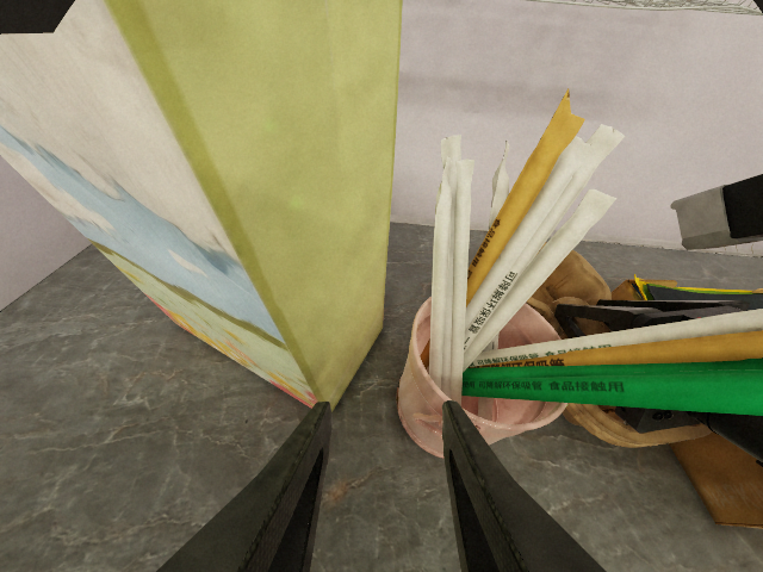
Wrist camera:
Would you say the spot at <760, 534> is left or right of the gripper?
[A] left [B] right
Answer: B
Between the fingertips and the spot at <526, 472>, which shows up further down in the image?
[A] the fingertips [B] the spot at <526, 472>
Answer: B
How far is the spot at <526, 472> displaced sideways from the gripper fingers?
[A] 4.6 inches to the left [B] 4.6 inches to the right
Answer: B
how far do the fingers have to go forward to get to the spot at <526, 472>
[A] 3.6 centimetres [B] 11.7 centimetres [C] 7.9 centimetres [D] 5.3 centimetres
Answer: D
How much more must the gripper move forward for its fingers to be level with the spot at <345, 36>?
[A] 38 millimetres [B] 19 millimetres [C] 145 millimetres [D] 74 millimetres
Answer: A
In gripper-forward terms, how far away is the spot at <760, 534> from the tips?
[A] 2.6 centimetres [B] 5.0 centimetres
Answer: A
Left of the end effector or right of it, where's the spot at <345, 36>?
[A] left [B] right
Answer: A
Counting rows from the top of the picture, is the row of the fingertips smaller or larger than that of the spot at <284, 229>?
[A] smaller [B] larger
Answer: B
